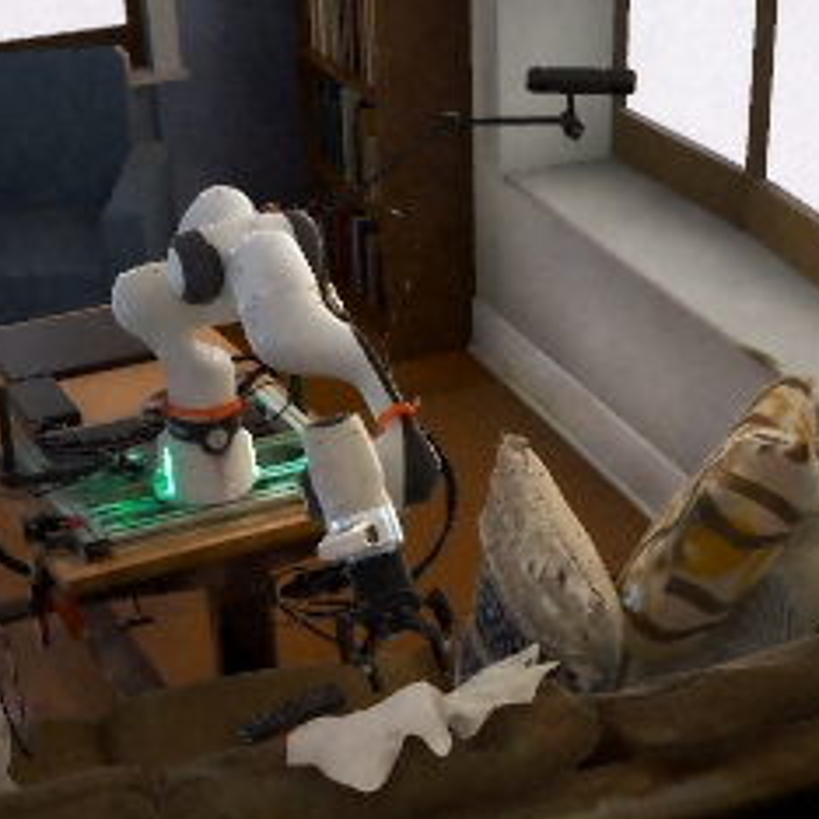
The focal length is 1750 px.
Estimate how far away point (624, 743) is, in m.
2.147
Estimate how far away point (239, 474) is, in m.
2.863
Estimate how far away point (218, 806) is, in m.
1.987
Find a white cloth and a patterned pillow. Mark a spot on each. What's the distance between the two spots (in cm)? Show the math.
White cloth: pixel (414, 708), depth ≈ 201.7 cm
Patterned pillow: pixel (698, 568), depth ≈ 240.2 cm
Offset across the image ≈ 45.5 cm
Depth offset = 240.2 − 201.7 = 38.5 cm
Straight-line distance = √(offset across the image² + depth offset²) = √(45.5² + 38.5²) = 59.6 cm
